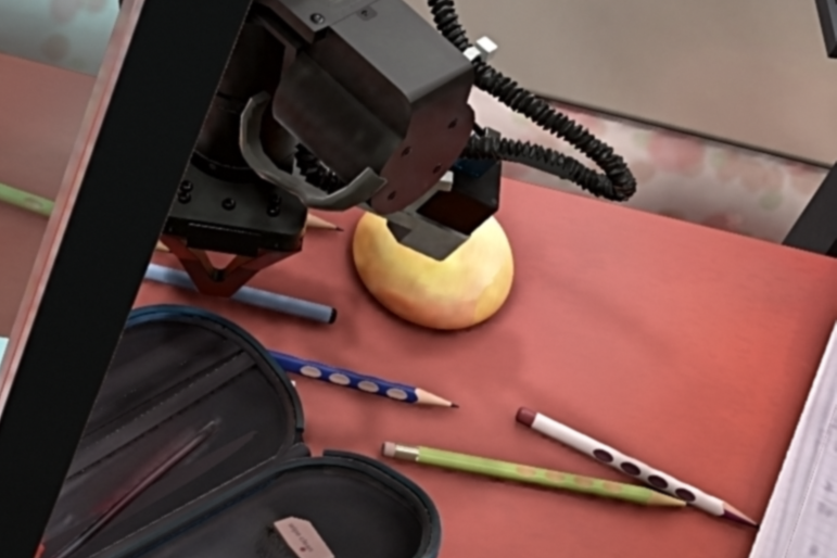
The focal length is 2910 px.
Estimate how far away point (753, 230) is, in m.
1.927
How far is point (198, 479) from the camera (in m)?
1.248
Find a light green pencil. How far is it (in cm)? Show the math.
Pixel: (457, 459)
Endpoints: (381, 448), (691, 504)
Size in the image = √((691 - 381)² + (504 - 448)²) = 315 px
True size ≈ 14.5 cm
Depth = focal length · true size / size in the image = 2910 · 14.5 / 315 = 134.0 cm
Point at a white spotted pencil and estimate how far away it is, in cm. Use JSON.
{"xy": [559, 431], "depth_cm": 131.7}
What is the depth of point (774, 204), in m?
1.915
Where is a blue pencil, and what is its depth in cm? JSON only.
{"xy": [340, 377], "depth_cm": 131.1}
